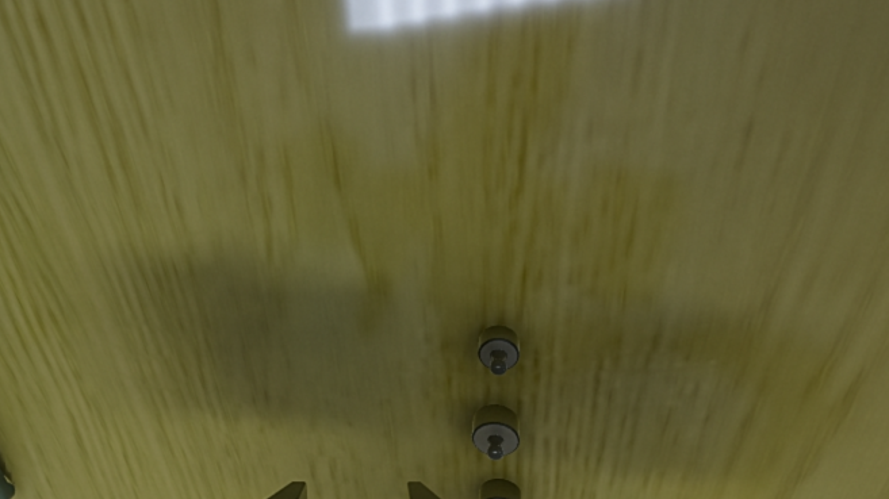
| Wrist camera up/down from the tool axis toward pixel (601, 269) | Up. |
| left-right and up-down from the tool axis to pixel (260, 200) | 1 inch to the left / 3 inches up. |
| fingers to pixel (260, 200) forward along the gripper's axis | 1 inch. |
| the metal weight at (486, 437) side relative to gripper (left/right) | Right. |
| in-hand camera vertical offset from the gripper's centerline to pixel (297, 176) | 3 inches up. |
